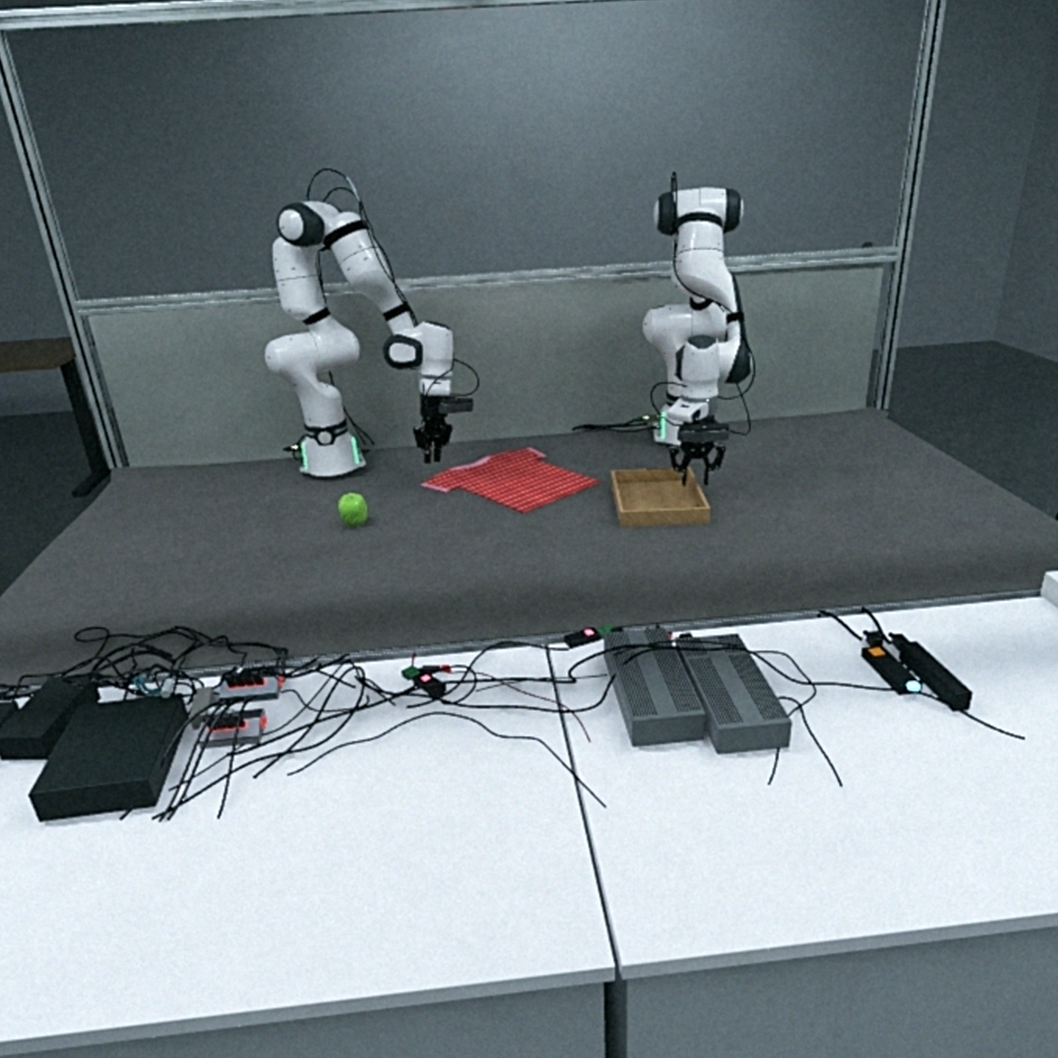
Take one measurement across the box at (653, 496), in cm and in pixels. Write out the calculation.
Actual size ≈ 21.9 cm
Opposite edges: (615, 498), (703, 495)
Apparent size = √((703 - 615)² + (498 - 495)²) = 88 px
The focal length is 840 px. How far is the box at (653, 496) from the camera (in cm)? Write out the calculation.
Depth = focal length × actual size / apparent size = 840 × 21.9 / 88 = 209.0 cm
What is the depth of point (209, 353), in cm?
247.6
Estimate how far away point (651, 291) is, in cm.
252.0
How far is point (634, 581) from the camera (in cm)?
175.9
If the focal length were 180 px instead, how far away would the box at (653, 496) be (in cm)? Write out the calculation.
Depth = focal length × actual size / apparent size = 180 × 21.9 / 88 = 44.8 cm
